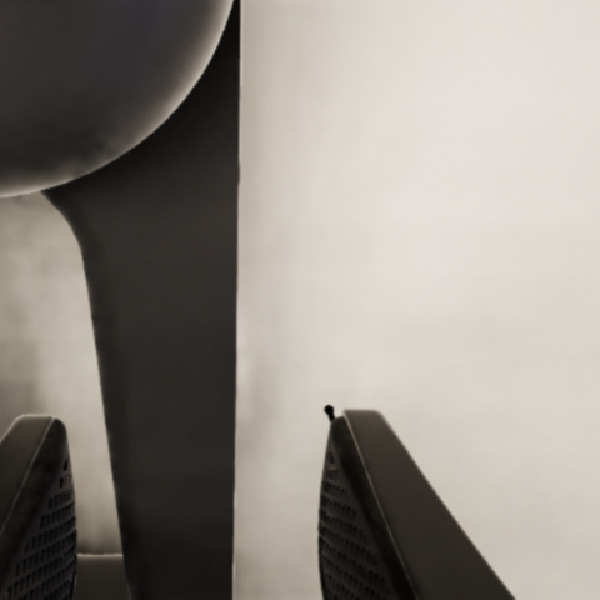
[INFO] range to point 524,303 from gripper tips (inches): 2
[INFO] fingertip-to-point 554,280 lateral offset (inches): right 2
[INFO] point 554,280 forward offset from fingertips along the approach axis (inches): 1
